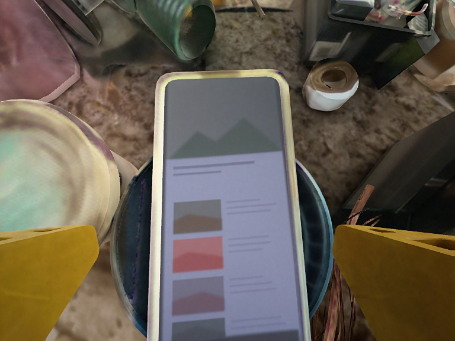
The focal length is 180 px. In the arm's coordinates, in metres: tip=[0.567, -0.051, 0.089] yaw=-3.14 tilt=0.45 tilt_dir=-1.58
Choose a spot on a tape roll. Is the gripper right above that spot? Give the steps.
Tape roll: pixel (325, 102)
Going straight down, the gripper lands at: (216, 229)
Offset right in the image ≈ 0.113 m
Offset up in the image ≈ 0.125 m
Image right, in the arm's axes = (cos(yaw), sin(yaw)) = (cos(-3.14), sin(-3.14)) = (-1.000, -0.002)
Image up, in the arm's axes = (-sin(yaw), cos(yaw)) = (0.002, -1.000)
Move = offset right × image right + offset up × image up = 0.113 × (-1.000, -0.002) + 0.125 × (0.002, -1.000) = (-0.113, -0.125) m
Target = tip + move = (0.567, -0.051) + (-0.113, -0.125) = (0.454, -0.176) m
Distance to move = √((-0.113)² + (-0.125)²) = 0.169 m
Lined up (within 0.02 m)? 0.169 ≥ 0.02, so no
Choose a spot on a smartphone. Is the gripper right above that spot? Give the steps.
Smartphone: pixel (216, 182)
Going straight down, the gripper lands at: (216, 229)
Offset right in the image ≈ -0.001 m
Offset up in the image ≈ 0.025 m
Image right, in the arm's axes = (cos(yaw), sin(yaw)) = (cos(-3.14), sin(-3.14)) = (-1.000, -0.002)
Image up, in the arm's axes = (-sin(yaw), cos(yaw)) = (0.002, -1.000)
Move = offset right × image right + offset up × image up = -0.001 × (-1.000, -0.002) + 0.025 × (0.002, -1.000) = (0.001, -0.025) m
Target = tip + move = (0.567, -0.051) + (0.001, -0.025) = (0.568, -0.076) m
Distance to move = √(0.001² + (-0.025)²) = 0.025 m
Lined up (within 0.02 m)? 0.025 ≥ 0.02, so no
